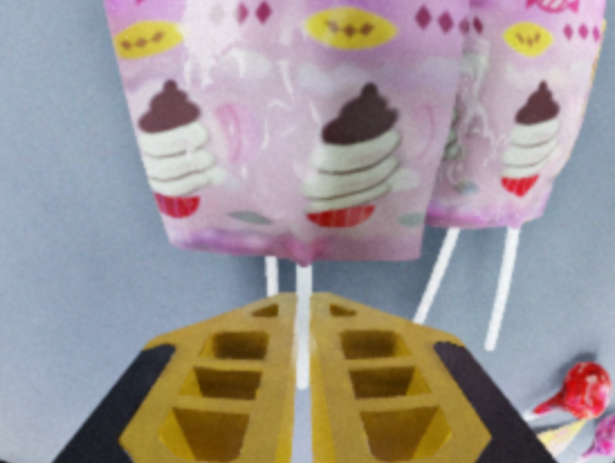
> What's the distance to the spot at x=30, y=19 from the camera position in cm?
7.7 centimetres.
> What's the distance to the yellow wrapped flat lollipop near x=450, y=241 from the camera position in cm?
10.9 centimetres.
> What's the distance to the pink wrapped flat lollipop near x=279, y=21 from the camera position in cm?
5.4 centimetres.
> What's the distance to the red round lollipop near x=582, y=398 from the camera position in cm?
14.8 centimetres.
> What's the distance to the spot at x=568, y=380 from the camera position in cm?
15.9 centimetres.
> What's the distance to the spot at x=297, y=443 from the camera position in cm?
19.0 centimetres.
